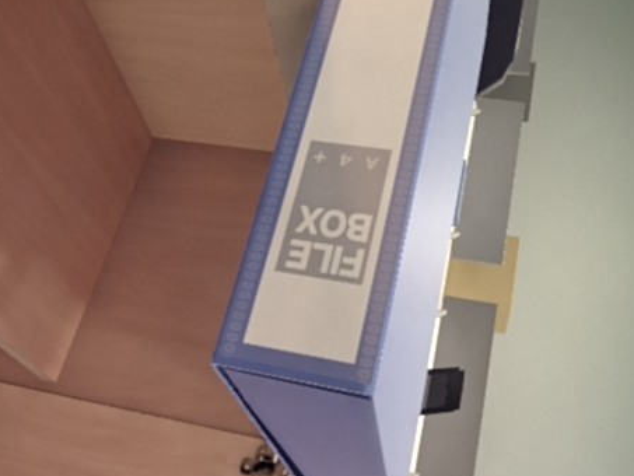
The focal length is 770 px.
Give me the range from the camera to the blue folder seen at <363, 300>.
0.176 metres
Which is the far one, the spot at <321, 424> or the spot at <227, 359>?
the spot at <321, 424>
What's the distance from my viewpoint to the spot at <275, 395>?
0.187 metres
In terms of distance from the camera, does the spot at <91, 445> exceed the spot at <386, 107>? (Y/N)
Y
The spot at <83, 228> from the blue folder seen at <363, 300>, distance?
0.799 metres
